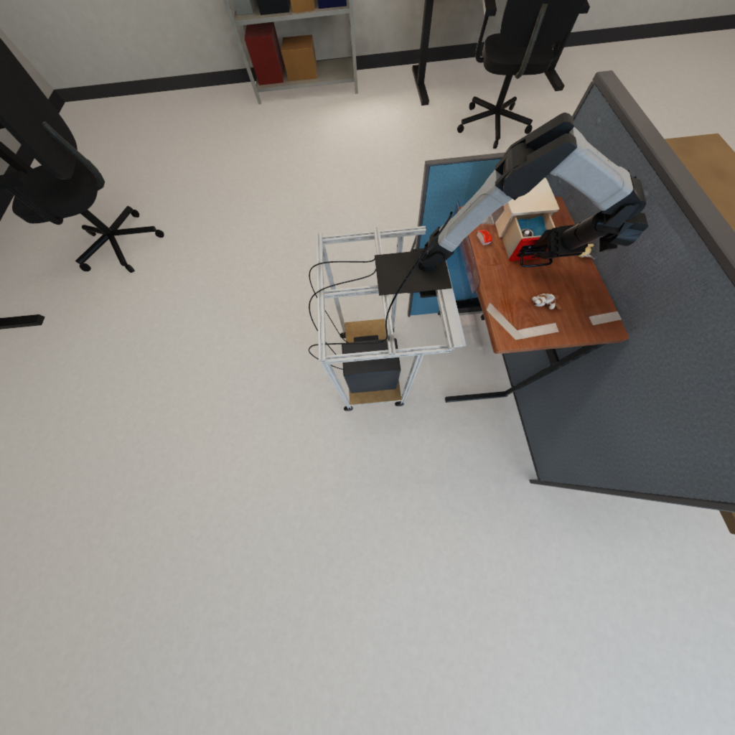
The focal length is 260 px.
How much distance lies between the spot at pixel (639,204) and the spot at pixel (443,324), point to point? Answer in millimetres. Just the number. 475
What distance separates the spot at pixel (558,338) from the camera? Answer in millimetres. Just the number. 781
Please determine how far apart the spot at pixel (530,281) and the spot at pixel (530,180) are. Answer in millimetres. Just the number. 393
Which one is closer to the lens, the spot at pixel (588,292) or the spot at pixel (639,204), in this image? spot at pixel (639,204)
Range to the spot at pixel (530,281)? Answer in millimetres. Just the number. 854
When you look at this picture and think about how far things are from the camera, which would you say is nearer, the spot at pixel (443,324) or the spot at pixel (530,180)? spot at pixel (530,180)
